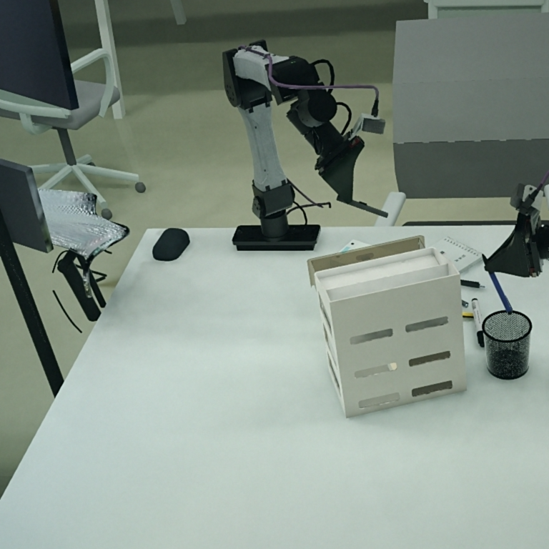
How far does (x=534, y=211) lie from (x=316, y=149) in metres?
0.424

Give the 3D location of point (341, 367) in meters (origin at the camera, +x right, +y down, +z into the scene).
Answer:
(0.118, 0.165, 1.863)

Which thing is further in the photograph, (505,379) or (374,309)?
(505,379)

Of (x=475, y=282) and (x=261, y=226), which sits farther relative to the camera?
(x=261, y=226)

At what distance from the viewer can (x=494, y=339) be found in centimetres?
190.2

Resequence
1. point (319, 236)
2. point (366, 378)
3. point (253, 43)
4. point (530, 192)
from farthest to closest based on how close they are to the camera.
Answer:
point (319, 236), point (253, 43), point (366, 378), point (530, 192)

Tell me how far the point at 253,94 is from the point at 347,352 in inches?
25.49

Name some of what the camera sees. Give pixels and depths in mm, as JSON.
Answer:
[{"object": "black mouse", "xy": [163, 249], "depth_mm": 2442}, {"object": "black mesh pen holder", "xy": [502, 348], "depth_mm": 1907}]

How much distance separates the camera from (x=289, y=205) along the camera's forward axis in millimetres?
2349

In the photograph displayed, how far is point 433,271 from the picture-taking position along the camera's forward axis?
186.0 cm

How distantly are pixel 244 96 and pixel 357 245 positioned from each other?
16.73 inches

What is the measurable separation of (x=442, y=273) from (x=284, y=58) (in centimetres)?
51.9

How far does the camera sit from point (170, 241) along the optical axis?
8.040 feet

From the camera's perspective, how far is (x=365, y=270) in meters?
1.932

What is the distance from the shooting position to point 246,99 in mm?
2201

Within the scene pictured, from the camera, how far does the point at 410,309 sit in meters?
1.821

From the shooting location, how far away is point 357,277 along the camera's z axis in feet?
6.289

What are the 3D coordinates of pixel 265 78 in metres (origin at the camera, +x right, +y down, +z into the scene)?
(-0.017, -0.376, 2.022)
